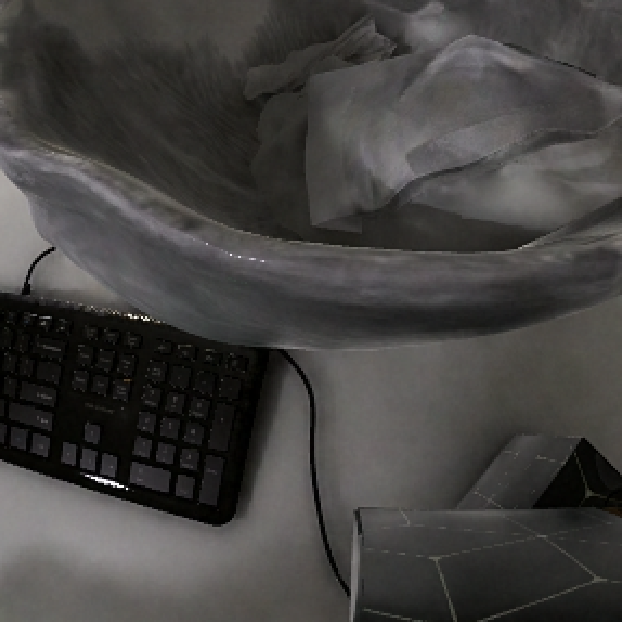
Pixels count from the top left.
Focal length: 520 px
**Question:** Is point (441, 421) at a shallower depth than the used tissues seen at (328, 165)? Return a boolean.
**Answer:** false

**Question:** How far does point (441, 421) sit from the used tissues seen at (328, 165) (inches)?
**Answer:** Around 8.9in.

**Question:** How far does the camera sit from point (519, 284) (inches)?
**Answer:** Roughly 4.1in from the viewpoint.

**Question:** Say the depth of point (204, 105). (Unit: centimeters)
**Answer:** 29.0cm or so.

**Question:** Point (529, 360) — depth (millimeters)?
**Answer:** Its depth is about 369mm.

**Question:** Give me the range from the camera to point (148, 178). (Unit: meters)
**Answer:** It's roughly 0.208m from the lens.

